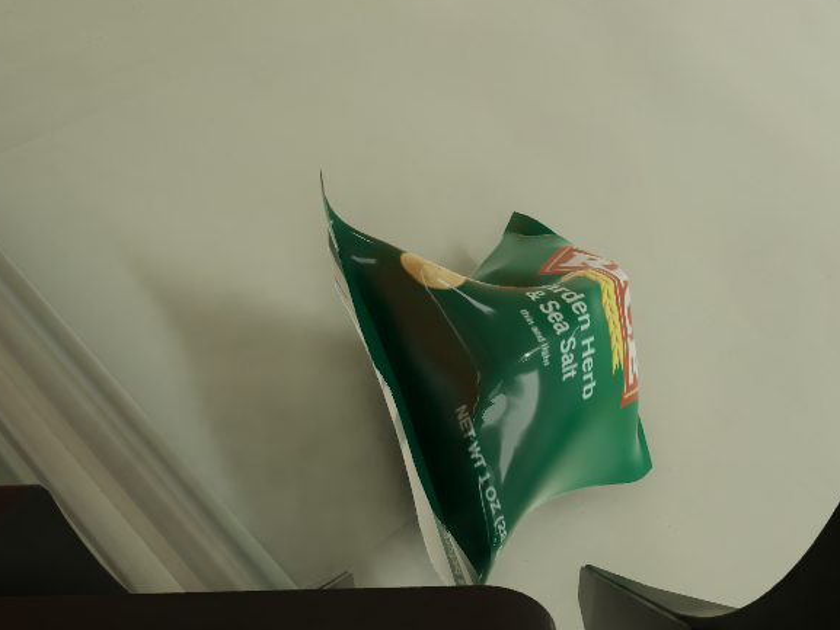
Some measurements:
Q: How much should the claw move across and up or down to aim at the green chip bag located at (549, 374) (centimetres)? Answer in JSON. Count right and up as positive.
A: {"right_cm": 2.3, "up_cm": 4.4}
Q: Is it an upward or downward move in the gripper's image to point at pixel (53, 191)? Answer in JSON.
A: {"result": "up"}
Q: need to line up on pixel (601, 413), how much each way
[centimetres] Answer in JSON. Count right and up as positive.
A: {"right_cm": 4.2, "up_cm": 2.2}
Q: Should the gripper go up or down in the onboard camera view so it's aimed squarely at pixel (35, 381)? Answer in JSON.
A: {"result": "up"}
